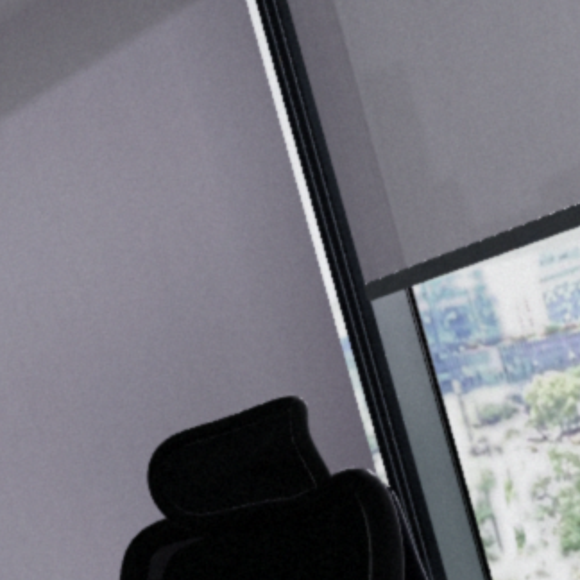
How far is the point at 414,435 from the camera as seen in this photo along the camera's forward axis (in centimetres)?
105.6

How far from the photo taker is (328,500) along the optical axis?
836 mm

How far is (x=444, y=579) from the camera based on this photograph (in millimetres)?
990

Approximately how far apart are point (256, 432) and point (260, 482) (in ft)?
0.242

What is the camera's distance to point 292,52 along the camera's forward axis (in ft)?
3.849

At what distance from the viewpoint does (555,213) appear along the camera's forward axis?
83.8cm

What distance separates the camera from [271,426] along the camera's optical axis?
91.1cm

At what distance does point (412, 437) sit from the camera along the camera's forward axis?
1049 mm

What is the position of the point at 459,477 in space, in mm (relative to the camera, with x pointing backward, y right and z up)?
(-1148, 326, -362)

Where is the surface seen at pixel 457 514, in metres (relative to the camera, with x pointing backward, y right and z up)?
(-1.092, 0.309, -0.417)

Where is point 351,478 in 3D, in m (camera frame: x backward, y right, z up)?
(-0.807, 0.082, -0.253)

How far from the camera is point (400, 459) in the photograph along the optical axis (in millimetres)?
1002

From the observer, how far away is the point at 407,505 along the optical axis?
3.389 feet
